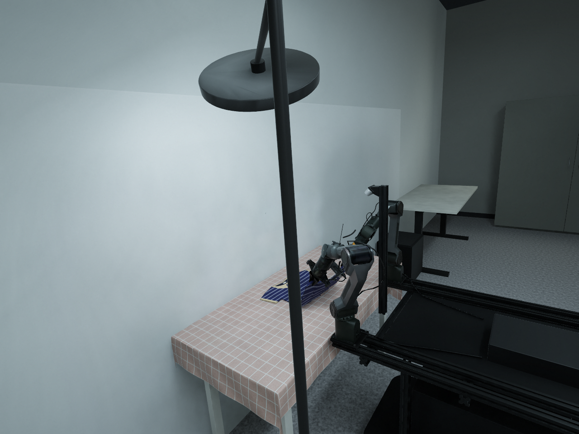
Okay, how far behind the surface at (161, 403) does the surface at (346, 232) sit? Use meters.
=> 1.36 metres
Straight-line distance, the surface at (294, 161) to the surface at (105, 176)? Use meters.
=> 1.15 metres
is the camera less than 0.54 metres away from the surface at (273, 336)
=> no
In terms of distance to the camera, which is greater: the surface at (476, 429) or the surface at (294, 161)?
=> the surface at (294, 161)
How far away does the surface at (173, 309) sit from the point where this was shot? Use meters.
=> 1.38 metres
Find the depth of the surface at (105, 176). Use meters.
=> 1.10 metres
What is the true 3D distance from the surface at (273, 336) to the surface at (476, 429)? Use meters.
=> 0.82 metres
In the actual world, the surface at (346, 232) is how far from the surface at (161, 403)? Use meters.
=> 1.84 metres
